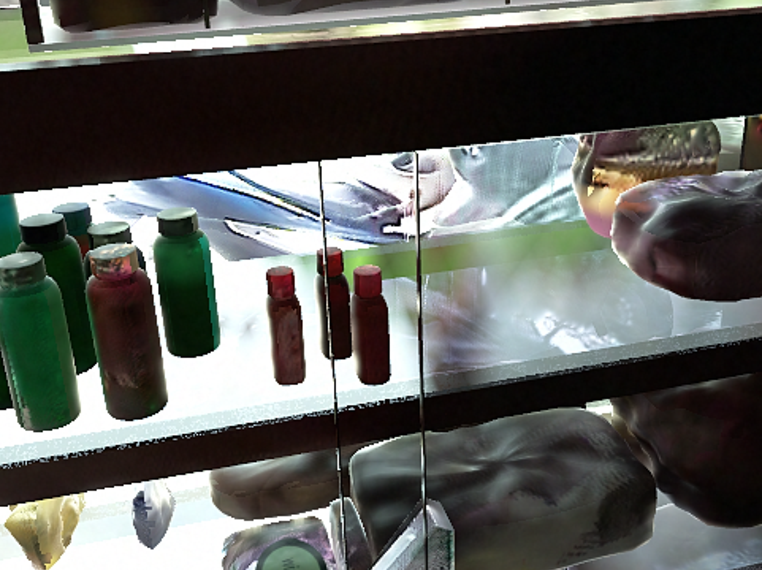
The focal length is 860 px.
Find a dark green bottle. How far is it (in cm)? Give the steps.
Pixel: (187, 273)
Edge pixels: (176, 207), (194, 357)
Apparent size = √((194 - 176)² + (357 - 207)²) = 151 px
Real size ≈ 10.3 cm
Depth = focal length · real size / apparent size = 860 · 10.3 / 151 = 58.7 cm
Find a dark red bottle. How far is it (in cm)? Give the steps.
Pixel: (281, 317)
Edge pixels: (278, 266), (291, 386)
Apparent size = √((291 - 278)² + (386 - 266)²) = 121 px
Real size ≈ 7.7 cm
Depth = focal length · real size / apparent size = 860 · 7.7 / 121 = 54.7 cm
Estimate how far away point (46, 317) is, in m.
0.491
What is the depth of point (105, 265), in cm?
48.7
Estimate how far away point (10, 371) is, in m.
0.499
